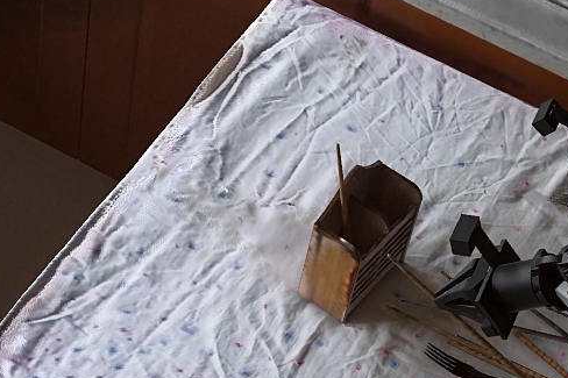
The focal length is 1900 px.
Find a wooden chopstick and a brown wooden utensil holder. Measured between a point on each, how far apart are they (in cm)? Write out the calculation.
Wooden chopstick: pixel (522, 375), depth ~ 230.9 cm
Brown wooden utensil holder: pixel (377, 236), depth ~ 236.4 cm
Gap across the image ~ 24.2 cm
Depth gap = 236.4 - 230.9 = 5.5 cm
Distance = sqrt(gap across the image**2 + depth gap**2) = sqrt(24.2**2 + 5.5**2) = 24.8 cm
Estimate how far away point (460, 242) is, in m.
2.143
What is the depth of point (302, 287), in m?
2.409
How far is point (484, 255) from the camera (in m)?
2.159
